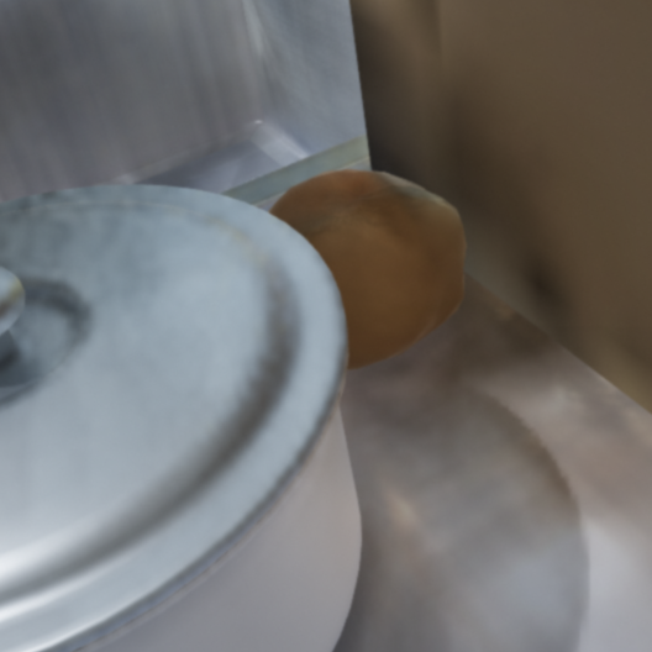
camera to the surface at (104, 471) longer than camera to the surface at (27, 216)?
no

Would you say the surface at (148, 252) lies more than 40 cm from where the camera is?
no

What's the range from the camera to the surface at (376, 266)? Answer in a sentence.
It's 31.6 cm away.

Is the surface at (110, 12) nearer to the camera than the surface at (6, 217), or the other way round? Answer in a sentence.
The surface at (6, 217) is closer.

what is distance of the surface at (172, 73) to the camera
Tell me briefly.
Depth: 97.0 cm.

